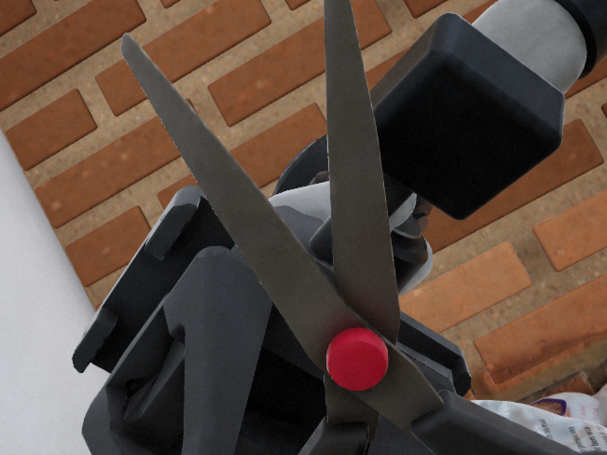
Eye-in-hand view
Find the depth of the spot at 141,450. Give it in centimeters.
20.1 centimeters
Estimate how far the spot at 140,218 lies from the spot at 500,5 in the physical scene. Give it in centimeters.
53.2 centimeters
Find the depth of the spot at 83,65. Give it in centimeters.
87.4 centimeters
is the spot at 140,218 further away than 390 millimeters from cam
yep
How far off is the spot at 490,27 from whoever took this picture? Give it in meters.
0.407 meters
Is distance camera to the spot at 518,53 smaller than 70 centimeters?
yep
